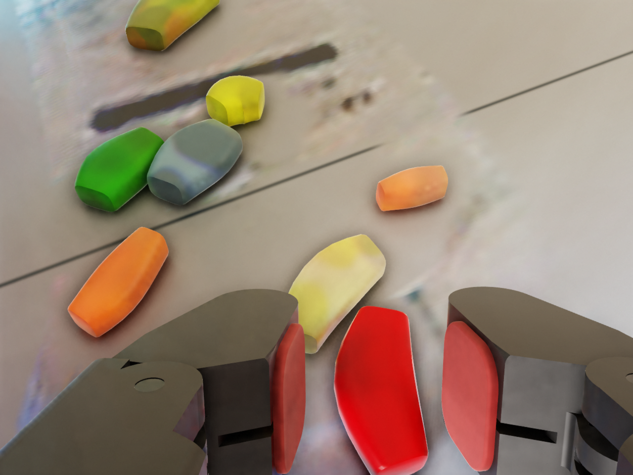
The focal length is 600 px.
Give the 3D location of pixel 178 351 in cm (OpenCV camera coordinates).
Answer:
(-3.2, 2.7, 14.1)

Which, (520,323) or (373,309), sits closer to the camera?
(520,323)

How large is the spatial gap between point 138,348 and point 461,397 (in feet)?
0.273

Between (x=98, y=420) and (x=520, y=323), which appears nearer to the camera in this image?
(x=98, y=420)

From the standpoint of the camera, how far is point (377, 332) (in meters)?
0.203

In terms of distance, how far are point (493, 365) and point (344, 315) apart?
8.1 centimetres

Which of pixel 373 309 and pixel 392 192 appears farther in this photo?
pixel 392 192

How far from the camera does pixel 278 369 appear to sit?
0.142m

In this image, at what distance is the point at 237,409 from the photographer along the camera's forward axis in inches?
5.42

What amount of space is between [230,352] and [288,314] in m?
0.026

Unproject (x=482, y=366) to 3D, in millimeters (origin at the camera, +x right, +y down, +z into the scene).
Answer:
(40, 31, 145)

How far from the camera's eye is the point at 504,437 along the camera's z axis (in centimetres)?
14.3

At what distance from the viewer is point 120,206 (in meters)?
0.252

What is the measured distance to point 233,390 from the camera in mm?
136

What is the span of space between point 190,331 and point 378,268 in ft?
0.295

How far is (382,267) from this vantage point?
22.4 centimetres

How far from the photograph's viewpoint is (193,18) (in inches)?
13.13
